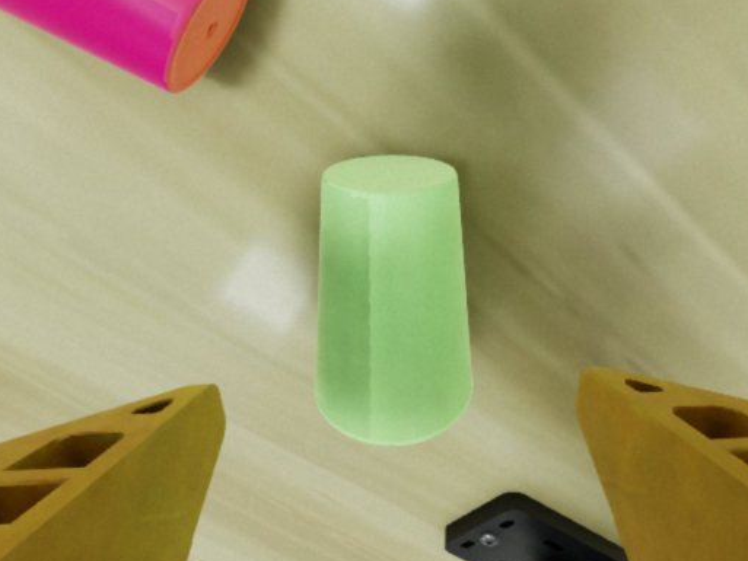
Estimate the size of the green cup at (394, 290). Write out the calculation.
Actual size: about 9.4 cm
Edges: (394, 155), (394, 445)
Size in pixels = 445 - 155 = 290 px
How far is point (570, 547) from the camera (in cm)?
24.7
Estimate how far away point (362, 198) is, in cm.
11.2
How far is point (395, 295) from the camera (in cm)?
11.9
